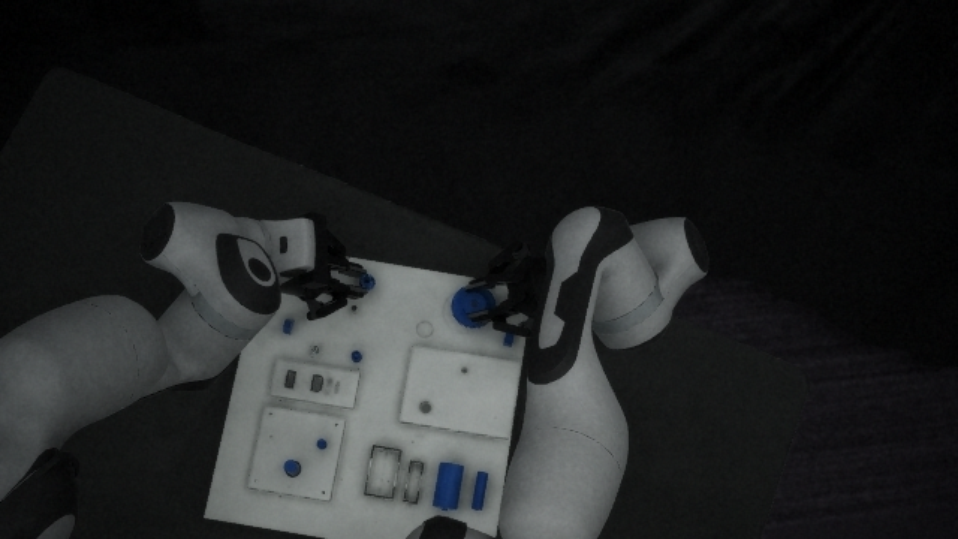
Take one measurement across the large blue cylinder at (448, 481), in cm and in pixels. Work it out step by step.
Actual size: about 6.1 cm
Endpoints: (444, 510), (452, 464)
Apparent size = sqrt((452 - 444)^2 + (510 - 464)^2) = 47 px
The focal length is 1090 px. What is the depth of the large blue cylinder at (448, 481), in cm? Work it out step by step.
Distance = focal length * actual size / apparent size = 1090 * 6.1 / 47 = 141.5 cm
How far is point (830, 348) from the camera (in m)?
2.312
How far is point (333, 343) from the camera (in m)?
1.501
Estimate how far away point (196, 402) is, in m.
1.476
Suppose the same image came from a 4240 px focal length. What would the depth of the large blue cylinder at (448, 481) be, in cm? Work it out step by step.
Distance = focal length * actual size / apparent size = 4240 * 6.1 / 47 = 550.3 cm
